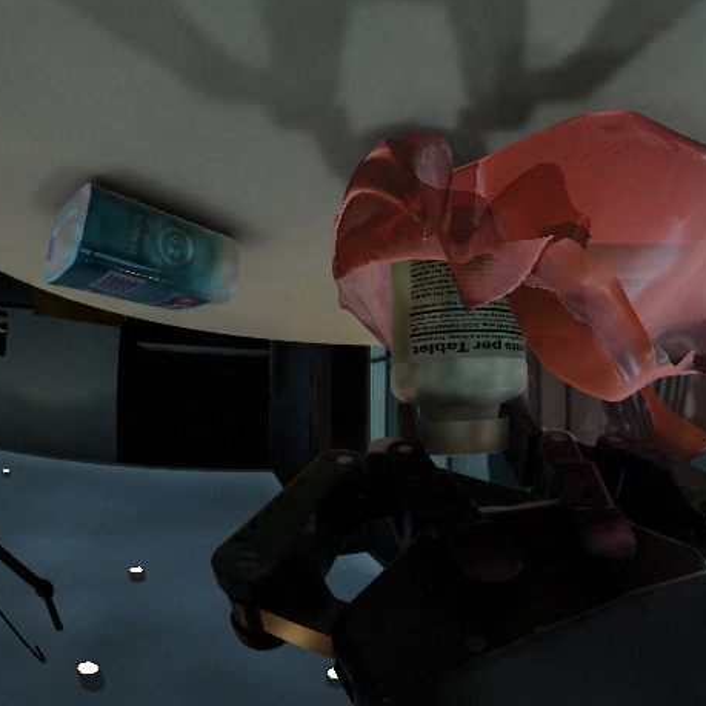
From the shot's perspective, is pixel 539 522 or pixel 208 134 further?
pixel 208 134

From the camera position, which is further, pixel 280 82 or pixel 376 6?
pixel 280 82

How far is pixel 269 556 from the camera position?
0.076m

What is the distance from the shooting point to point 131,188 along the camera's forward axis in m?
0.145

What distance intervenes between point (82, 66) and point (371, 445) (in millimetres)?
148

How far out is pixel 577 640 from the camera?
3.0 centimetres

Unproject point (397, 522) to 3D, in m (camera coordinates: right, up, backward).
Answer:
(0.013, -0.052, -0.116)

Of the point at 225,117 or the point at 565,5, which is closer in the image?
the point at 565,5

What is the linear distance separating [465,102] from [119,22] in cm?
9.9

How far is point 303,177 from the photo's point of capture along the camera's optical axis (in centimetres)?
14.7

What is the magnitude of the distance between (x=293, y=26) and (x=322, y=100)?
0.030 metres

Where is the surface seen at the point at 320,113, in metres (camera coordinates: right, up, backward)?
(-0.011, 0.073, -0.107)

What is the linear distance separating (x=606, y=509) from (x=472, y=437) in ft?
0.219

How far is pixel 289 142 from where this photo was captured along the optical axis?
0.123m

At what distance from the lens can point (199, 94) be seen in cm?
9.4

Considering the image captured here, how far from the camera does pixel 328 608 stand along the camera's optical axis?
0.071m

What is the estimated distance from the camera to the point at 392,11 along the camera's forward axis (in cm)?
6.7
